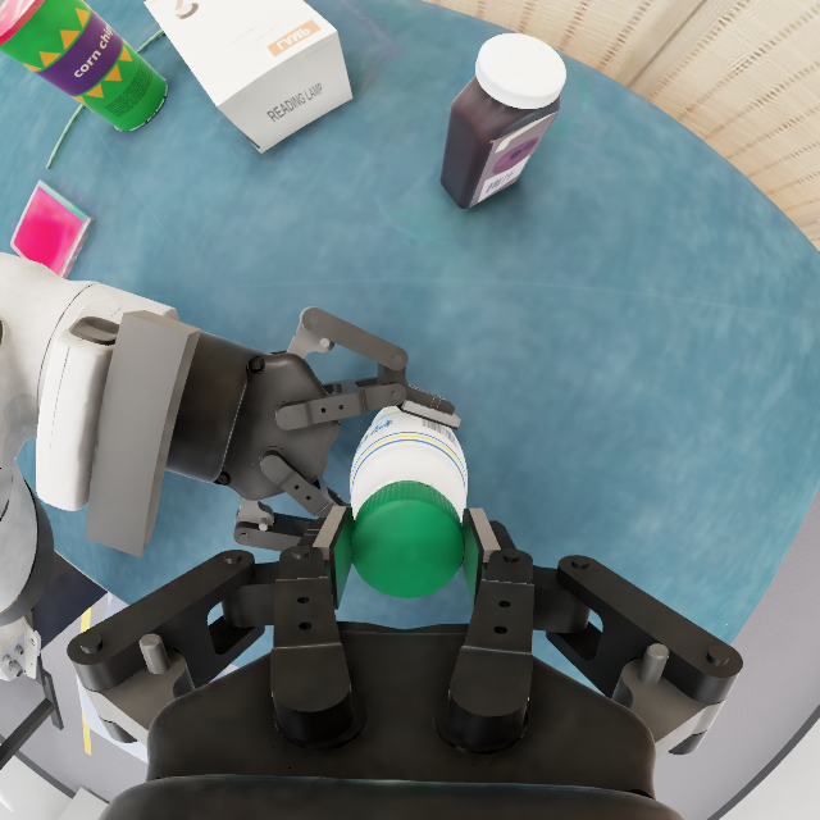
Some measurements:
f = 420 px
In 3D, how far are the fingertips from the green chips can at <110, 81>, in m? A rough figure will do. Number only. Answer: 0.43
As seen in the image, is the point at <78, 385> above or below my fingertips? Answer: above
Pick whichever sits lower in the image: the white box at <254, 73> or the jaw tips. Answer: the jaw tips
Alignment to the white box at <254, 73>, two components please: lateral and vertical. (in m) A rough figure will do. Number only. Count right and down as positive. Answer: -0.11, -0.27
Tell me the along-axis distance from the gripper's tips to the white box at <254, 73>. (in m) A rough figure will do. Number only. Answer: 0.10
